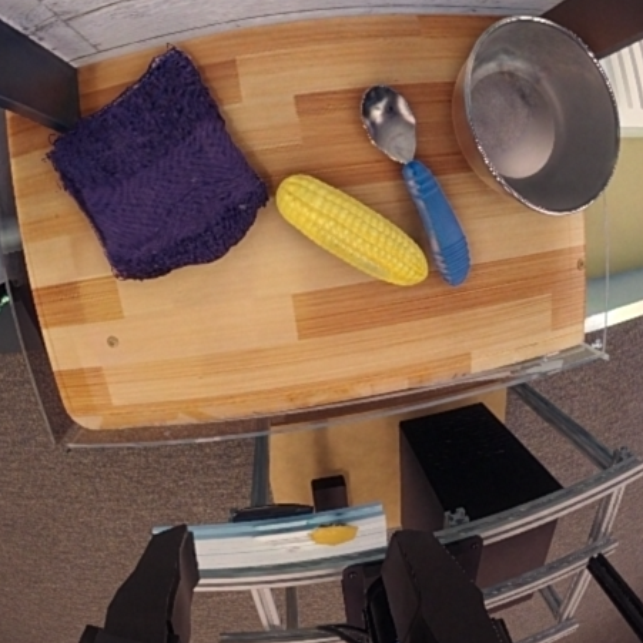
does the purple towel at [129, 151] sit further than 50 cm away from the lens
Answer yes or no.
no
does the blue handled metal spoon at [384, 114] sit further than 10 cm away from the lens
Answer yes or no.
yes
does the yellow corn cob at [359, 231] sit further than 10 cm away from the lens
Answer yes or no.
yes
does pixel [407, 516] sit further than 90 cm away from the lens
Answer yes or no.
no
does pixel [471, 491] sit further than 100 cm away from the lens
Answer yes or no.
no
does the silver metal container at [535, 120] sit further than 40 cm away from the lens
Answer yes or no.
no
